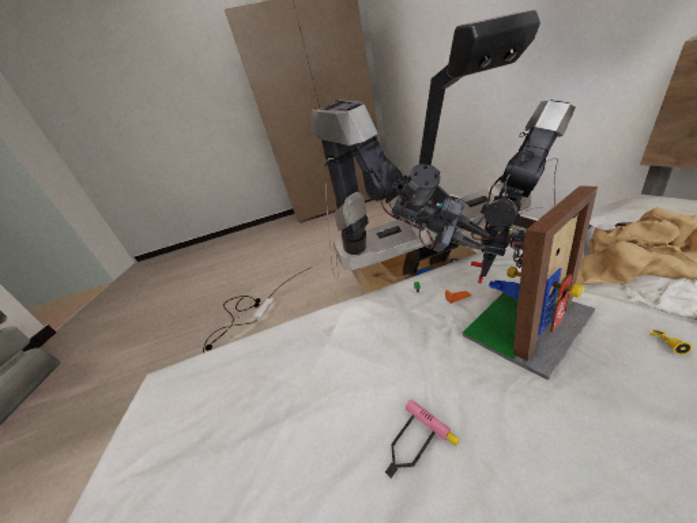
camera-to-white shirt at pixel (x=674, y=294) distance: 22.0 inches
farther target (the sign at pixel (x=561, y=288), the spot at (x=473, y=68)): the spot at (x=473, y=68)
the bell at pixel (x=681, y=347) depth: 18.8 inches
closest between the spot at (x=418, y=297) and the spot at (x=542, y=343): the spot at (x=542, y=343)
